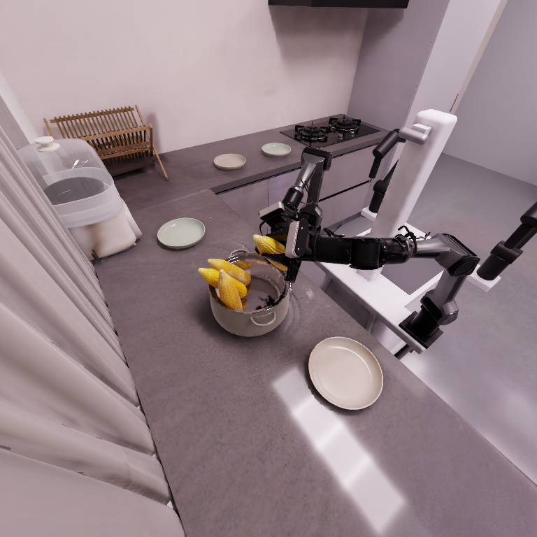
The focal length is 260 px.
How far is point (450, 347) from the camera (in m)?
1.705
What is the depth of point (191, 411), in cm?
65.1
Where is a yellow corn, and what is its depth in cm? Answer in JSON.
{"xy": [275, 248], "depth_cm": 63.1}
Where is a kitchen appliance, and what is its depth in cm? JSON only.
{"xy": [87, 221], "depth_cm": 88.1}
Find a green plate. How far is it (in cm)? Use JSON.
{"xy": [274, 150], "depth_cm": 179.5}
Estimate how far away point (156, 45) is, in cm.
140.0
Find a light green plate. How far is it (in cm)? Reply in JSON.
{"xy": [174, 234], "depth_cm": 113.3}
